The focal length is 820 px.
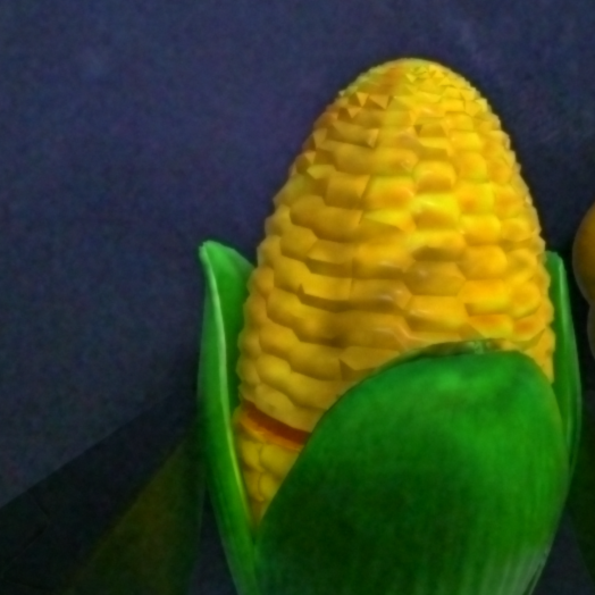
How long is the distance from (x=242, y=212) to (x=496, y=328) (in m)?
0.07

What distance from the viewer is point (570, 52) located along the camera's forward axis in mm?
143

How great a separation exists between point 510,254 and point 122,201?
72mm

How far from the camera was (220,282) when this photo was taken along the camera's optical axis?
105mm

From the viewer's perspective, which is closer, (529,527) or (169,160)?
(529,527)

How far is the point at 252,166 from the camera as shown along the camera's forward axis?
0.14 metres

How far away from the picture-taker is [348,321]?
0.08m

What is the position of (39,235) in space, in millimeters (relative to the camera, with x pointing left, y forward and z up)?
(42, 134, 10)

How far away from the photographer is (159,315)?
13.8 cm

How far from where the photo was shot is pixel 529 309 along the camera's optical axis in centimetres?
8.6

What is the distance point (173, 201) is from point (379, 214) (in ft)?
0.20

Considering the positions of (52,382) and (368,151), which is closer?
(368,151)

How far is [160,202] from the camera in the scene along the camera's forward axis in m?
0.14

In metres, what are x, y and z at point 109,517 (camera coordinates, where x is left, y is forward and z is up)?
(0.016, 0.071, -0.019)

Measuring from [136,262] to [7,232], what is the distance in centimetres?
2.1

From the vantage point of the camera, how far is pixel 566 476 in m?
0.08

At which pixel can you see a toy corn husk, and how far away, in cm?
(409, 520), 7.2 cm

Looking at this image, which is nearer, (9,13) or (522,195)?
(522,195)
